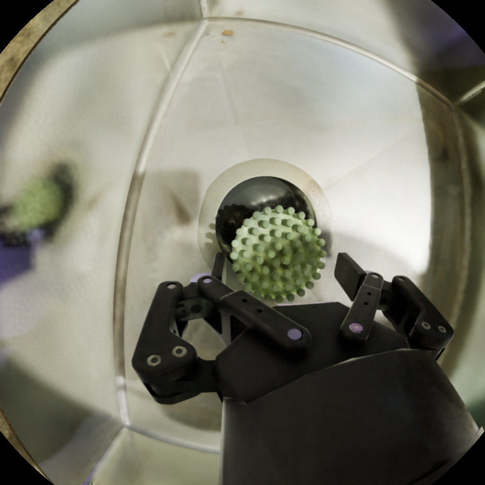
Work out how much the end effector should move sideways and vertically to point at the spot at pixel (451, 198). -> Shift it 225 mm right and 63 mm up.
Give the fingertip-relative position of the spot at pixel (400, 111), gripper frame. -> 157 mm right, 156 mm up and 60 mm forward.
need to line up on the spot at pixel (306, 171), how much each way -> Approximately 24 mm right and 67 mm up.
